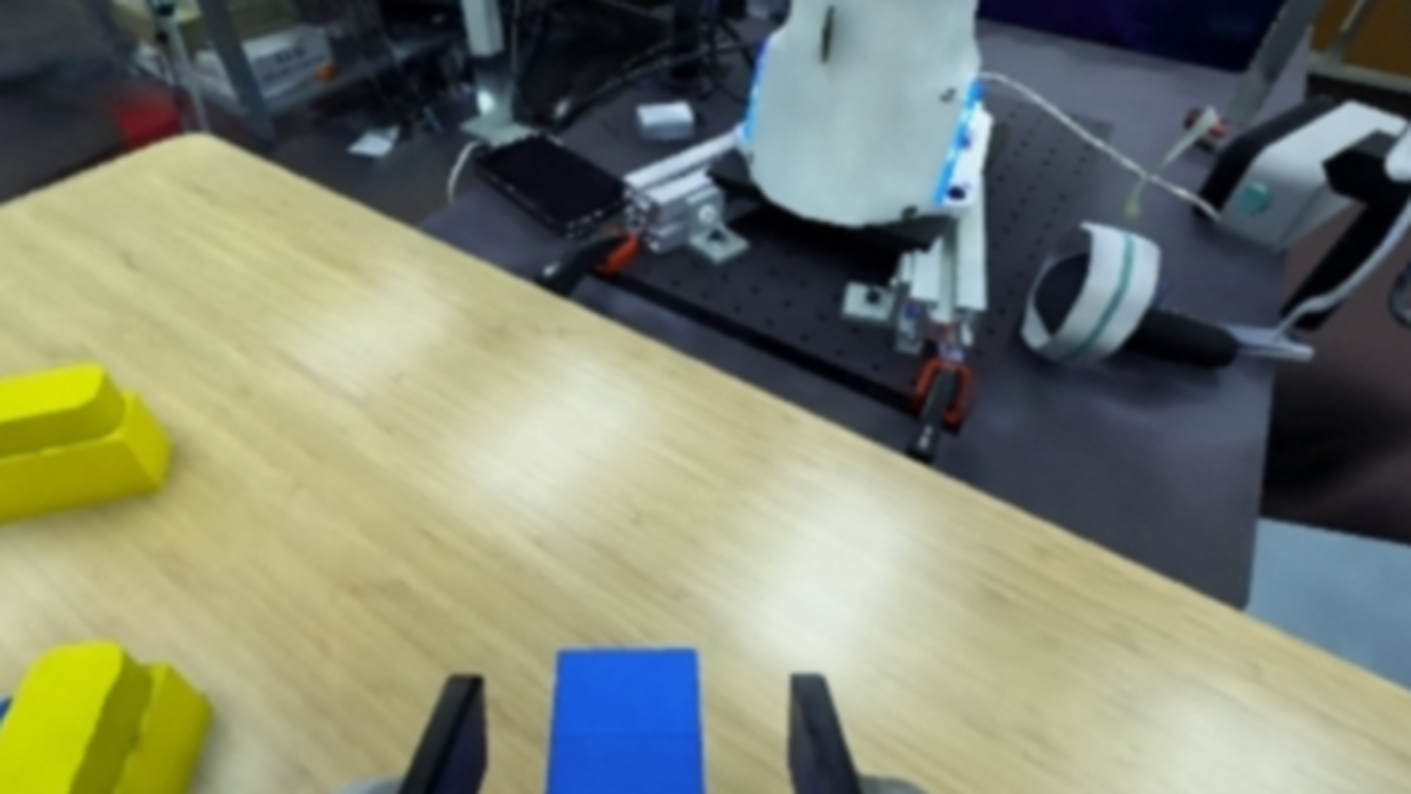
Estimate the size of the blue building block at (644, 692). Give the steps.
Real size: about 3.1 cm
Endpoints: (553, 692), (698, 692)
Apparent size = 698 - 553 = 145 px
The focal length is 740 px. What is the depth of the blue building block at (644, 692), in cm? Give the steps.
Distance from the camera = focal length * real size / apparent size = 740 * 3.1 / 145 = 15.8 cm
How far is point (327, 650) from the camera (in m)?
0.30
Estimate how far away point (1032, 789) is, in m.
0.26
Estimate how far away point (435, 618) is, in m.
0.31
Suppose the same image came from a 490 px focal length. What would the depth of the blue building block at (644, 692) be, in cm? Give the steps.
Distance from the camera = focal length * real size / apparent size = 490 * 3.1 / 145 = 10.5 cm
